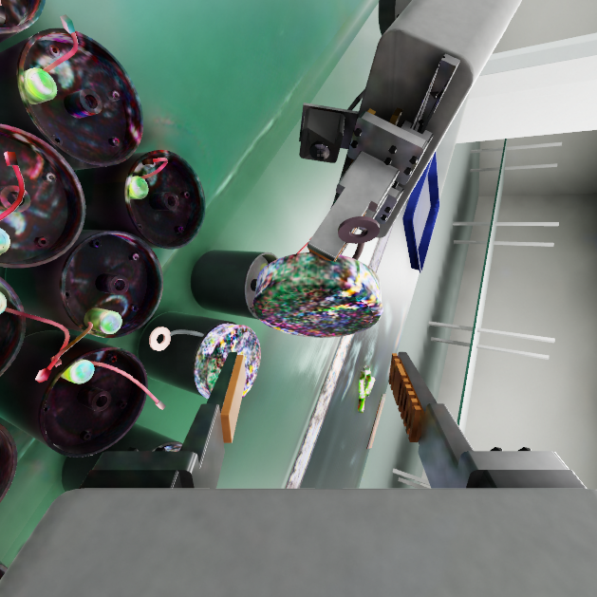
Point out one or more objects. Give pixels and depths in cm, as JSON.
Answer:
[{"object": "conveyor side rail", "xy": [304, 454], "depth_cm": 70.8}, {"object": "speckled round disc", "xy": [346, 283], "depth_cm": 17.4}]

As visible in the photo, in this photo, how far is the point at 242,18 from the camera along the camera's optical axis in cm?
43.7

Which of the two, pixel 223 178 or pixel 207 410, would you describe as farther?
pixel 223 178

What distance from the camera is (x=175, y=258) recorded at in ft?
1.28

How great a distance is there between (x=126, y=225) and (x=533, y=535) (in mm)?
276

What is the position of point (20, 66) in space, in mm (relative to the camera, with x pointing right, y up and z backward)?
(-147, 123, -188)

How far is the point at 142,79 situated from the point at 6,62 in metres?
0.16

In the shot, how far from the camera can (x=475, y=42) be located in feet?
0.50

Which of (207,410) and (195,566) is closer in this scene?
(195,566)

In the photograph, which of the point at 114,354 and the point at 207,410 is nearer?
the point at 207,410

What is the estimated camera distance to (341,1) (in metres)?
0.65

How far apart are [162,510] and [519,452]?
0.304ft

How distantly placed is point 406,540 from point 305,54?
0.66 meters

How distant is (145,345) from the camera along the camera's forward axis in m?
0.34

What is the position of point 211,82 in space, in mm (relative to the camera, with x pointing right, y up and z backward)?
(-100, 247, -405)

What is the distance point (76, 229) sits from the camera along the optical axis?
8.79 inches

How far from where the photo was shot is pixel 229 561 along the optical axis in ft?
0.23

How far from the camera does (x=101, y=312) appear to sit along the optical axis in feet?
0.80
